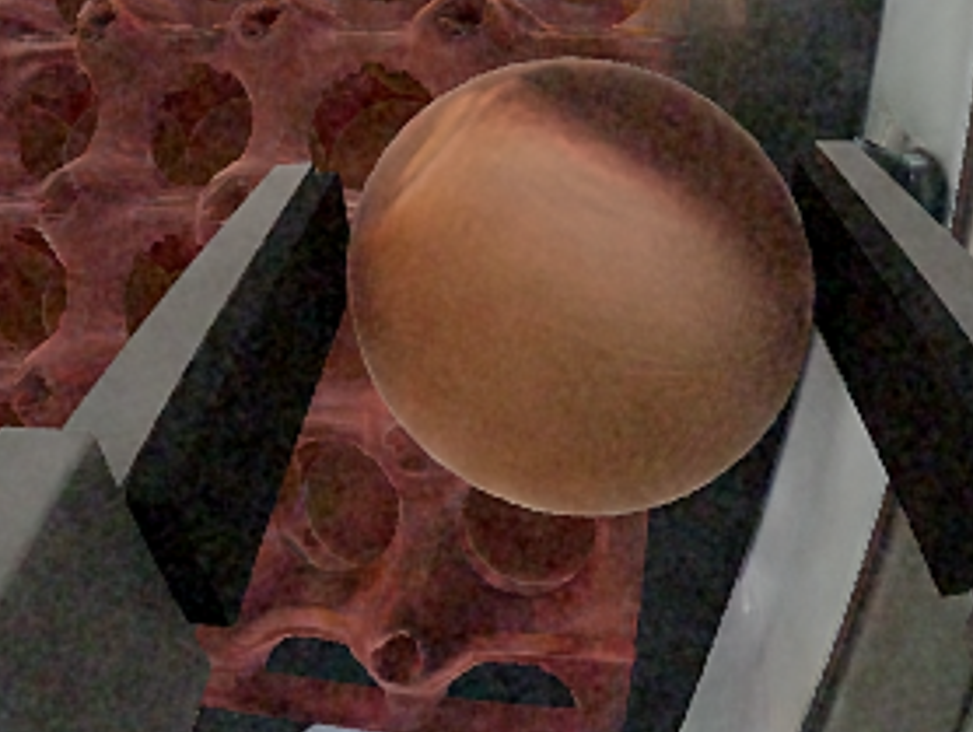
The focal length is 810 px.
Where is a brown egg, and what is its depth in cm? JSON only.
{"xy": [607, 313], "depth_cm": 5.4}
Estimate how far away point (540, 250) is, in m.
0.054
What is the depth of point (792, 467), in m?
0.270
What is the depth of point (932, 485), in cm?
4.6
